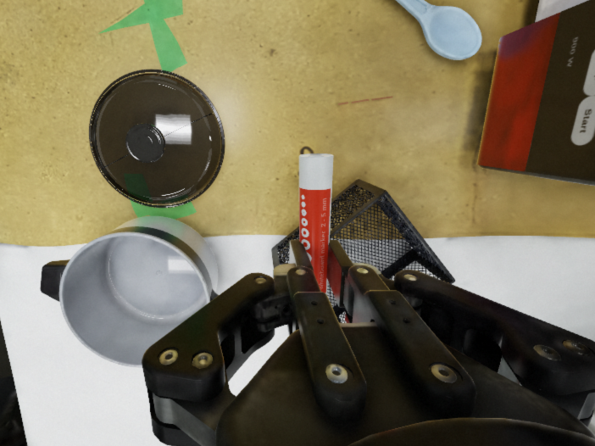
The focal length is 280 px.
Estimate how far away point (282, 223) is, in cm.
27.9
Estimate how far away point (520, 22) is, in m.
0.237
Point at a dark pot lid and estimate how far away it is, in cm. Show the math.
Position in the image: (149, 121)
Opposite edges: (106, 88), (207, 189)
Size in pixels = √((207 − 106)² + (189 − 88)²) = 143 px
Real size ≈ 12.0 cm
Distance = focal length × real size ÷ size in pixels = 280 × 12.0 ÷ 143 = 23.5 cm
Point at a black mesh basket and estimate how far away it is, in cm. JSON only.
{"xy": [411, 237], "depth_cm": 24.7}
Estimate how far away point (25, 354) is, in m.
0.313
